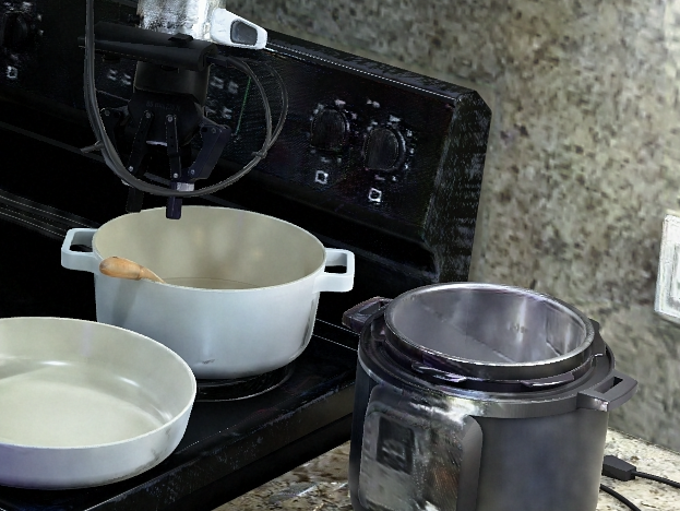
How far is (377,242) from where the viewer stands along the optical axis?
98.55 inches

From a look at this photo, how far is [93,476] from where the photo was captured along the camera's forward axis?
2.106m

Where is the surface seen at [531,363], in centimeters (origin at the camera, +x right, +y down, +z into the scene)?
(17.5, 9.8, 210.3)

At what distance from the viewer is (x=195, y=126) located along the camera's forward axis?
7.624 ft

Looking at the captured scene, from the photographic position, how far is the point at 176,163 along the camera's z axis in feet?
7.630

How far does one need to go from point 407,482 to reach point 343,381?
0.292 metres

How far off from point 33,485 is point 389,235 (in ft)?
1.811

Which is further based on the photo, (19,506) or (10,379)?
(10,379)

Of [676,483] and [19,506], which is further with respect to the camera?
[676,483]

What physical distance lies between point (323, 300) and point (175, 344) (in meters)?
0.280

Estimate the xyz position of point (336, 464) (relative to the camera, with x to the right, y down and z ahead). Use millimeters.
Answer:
(-3, 214, 2356)

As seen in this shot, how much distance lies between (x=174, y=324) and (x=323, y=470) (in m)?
0.212

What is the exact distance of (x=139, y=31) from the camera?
2264 mm

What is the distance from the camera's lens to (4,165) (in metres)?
2.840

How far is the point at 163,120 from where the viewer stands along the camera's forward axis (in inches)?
91.84

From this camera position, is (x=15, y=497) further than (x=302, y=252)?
No

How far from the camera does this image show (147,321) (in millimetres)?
2334
